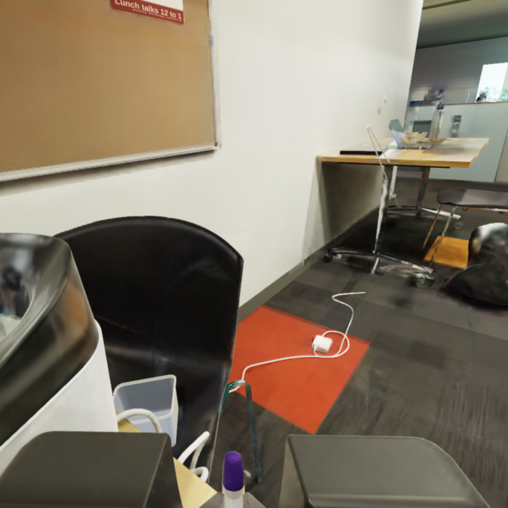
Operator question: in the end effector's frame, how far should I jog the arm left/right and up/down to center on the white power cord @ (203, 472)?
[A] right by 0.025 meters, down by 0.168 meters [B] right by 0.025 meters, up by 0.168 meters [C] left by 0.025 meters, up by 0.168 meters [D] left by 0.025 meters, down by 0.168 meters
[D] left by 0.025 meters, down by 0.168 meters
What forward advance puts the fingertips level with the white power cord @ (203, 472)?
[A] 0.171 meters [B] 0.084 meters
[A] 0.171 meters
